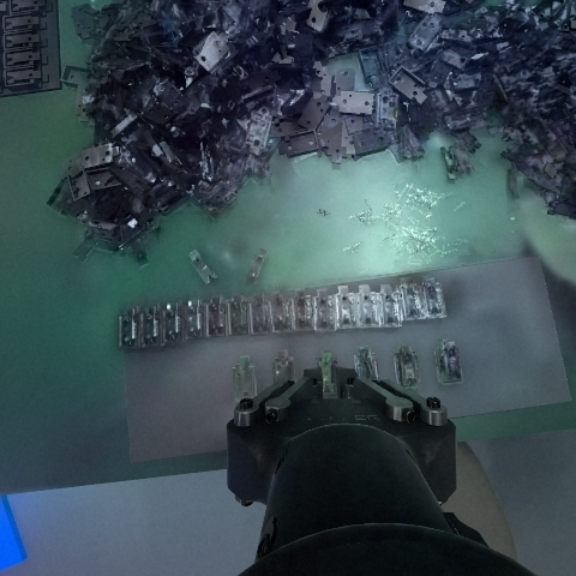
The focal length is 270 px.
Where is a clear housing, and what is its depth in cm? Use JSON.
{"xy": [429, 304], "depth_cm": 23.4}
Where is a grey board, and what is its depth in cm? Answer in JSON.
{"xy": [507, 325], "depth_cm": 23.9}
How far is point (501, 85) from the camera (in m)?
0.256
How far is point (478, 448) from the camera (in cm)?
89.2
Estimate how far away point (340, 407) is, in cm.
12.5
